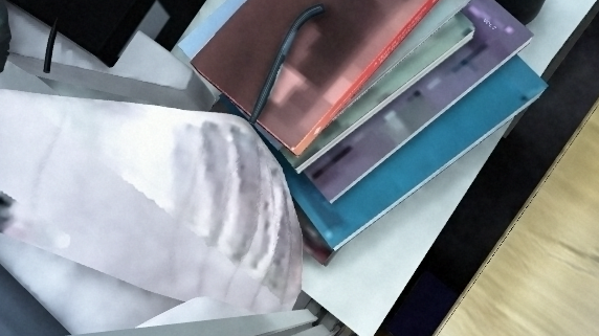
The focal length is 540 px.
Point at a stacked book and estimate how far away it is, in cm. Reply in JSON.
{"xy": [361, 24], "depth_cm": 49.9}
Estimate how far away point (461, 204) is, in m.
1.281
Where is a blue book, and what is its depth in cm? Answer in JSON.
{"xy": [459, 134], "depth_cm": 54.9}
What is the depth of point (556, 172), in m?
0.543
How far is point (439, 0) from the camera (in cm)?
52.1
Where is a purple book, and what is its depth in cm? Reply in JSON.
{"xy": [402, 122], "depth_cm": 54.3}
